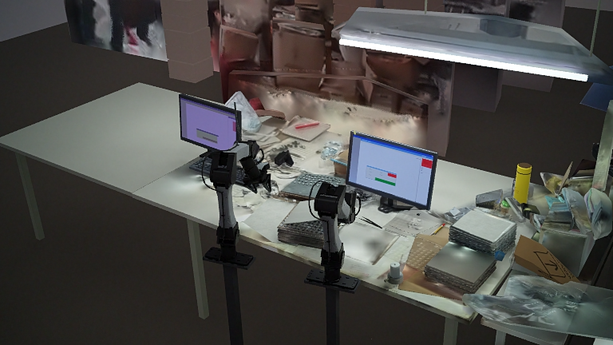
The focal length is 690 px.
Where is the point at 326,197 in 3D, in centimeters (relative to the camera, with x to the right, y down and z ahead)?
(7.4, 9.1, 248.5)

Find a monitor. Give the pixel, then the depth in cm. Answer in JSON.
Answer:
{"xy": [412, 168], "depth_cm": 305.7}

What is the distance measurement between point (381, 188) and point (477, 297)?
0.790 meters

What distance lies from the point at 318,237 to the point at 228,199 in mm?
437

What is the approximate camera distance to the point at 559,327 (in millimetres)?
2401

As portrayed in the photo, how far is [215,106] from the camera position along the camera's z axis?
3522 mm

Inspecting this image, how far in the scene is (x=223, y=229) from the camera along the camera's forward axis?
110.09 inches

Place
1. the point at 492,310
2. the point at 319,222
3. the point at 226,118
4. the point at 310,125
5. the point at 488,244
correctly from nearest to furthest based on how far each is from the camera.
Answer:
1. the point at 492,310
2. the point at 488,244
3. the point at 319,222
4. the point at 226,118
5. the point at 310,125

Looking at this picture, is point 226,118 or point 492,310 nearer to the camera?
point 492,310

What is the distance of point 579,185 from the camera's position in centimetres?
294.0

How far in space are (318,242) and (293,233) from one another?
0.388ft

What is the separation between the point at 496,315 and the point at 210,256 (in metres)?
1.166

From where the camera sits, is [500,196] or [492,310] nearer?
[492,310]

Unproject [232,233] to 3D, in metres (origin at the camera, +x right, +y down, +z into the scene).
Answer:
(-0.301, 0.249, 2.793)

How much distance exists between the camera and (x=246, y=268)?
9.202 ft

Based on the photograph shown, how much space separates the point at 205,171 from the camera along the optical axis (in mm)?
3589

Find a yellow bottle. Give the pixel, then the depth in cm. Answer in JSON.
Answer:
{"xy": [525, 182], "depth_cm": 309.8}

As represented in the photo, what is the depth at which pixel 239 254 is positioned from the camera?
2.870 metres

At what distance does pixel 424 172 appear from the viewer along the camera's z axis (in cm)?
302.5
